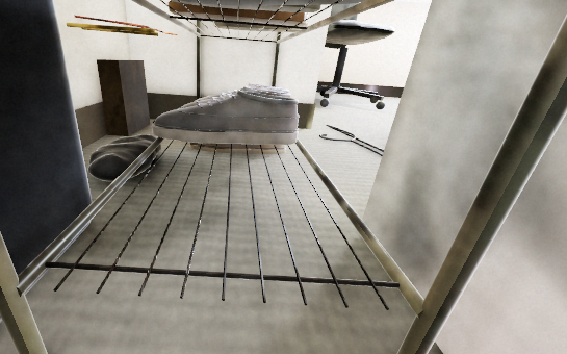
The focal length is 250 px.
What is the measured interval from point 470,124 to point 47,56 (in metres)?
0.42

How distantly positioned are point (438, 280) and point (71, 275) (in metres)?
0.35

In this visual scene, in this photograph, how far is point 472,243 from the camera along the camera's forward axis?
0.17 metres

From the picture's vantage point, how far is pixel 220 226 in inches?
15.43

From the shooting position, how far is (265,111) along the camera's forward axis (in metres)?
0.45

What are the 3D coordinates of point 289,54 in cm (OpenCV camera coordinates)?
(0.5, -45.5, 95.0)

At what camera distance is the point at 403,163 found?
34.2cm

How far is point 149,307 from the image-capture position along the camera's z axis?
0.809 ft

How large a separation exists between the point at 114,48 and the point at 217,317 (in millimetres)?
873

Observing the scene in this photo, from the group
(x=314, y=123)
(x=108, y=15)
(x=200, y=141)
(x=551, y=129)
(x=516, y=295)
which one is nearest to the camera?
(x=551, y=129)

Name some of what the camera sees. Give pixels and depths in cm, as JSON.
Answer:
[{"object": "shoe rack", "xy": [540, 118], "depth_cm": 14.1}, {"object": "grey trainer", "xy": [261, 124], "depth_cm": 45.8}]

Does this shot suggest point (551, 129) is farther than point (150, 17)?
No

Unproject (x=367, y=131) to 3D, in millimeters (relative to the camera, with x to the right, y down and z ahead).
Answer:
(328, -195, 1158)

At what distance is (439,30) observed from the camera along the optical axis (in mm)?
298

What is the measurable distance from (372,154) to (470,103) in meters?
0.61

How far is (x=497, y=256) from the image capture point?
9.10 inches

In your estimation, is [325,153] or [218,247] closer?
[218,247]

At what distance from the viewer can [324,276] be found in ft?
1.12
